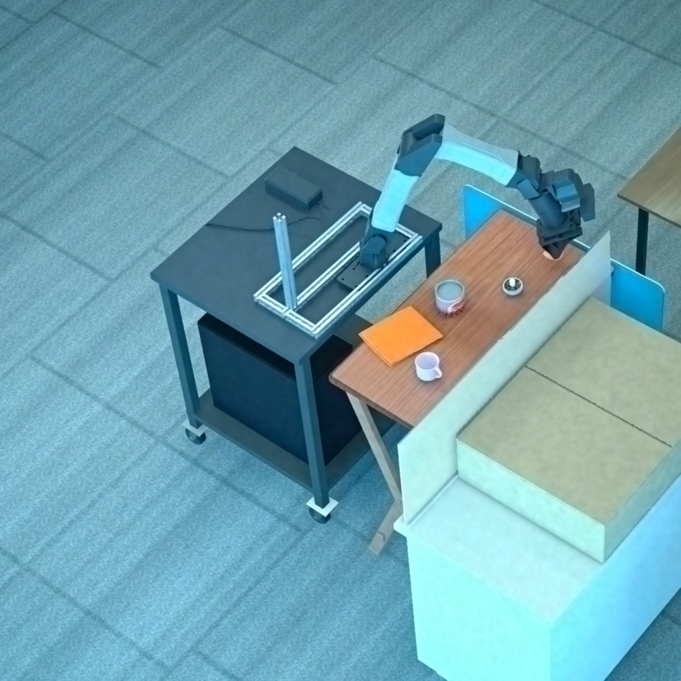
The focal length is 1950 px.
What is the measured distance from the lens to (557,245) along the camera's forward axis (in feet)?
14.478

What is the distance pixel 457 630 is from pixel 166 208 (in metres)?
1.871

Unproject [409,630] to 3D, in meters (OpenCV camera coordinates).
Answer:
(0.167, 0.696, 4.696)

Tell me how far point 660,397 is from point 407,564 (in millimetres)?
931

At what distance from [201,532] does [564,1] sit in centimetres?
224.7

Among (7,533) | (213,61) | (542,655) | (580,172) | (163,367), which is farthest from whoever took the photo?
(213,61)

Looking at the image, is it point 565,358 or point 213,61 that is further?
point 213,61

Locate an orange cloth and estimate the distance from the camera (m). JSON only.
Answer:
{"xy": [389, 345], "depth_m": 4.356}

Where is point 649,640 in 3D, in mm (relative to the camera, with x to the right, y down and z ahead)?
(732, 711, 4624)

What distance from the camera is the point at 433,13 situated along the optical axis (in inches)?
243.13

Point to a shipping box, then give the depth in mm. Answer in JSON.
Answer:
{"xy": [567, 433], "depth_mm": 4134}

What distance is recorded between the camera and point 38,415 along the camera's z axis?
17.140 ft

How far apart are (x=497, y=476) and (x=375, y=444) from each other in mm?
387

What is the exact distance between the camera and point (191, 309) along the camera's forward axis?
5.432 metres

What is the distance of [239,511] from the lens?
16.294ft

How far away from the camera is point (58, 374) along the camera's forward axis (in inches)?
209.17

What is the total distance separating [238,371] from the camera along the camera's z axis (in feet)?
15.678

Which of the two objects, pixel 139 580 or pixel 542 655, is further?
pixel 139 580

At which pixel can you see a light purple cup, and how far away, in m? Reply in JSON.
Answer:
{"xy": [423, 363], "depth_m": 4.307}

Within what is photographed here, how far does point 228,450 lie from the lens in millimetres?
5096
